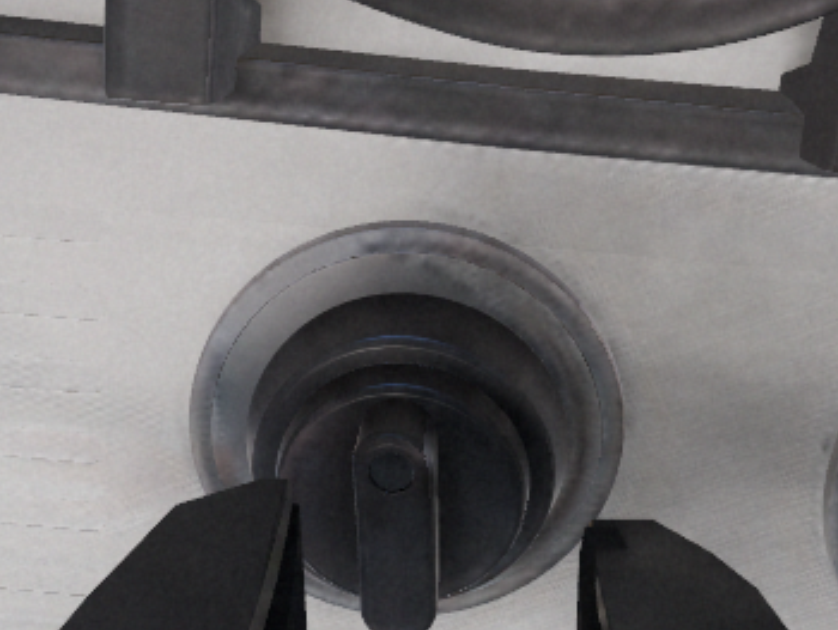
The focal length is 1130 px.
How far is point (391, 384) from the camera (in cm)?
11.3
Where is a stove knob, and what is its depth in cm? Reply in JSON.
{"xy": [353, 396], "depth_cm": 11.3}
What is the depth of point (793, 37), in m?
0.116
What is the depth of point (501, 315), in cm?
12.3
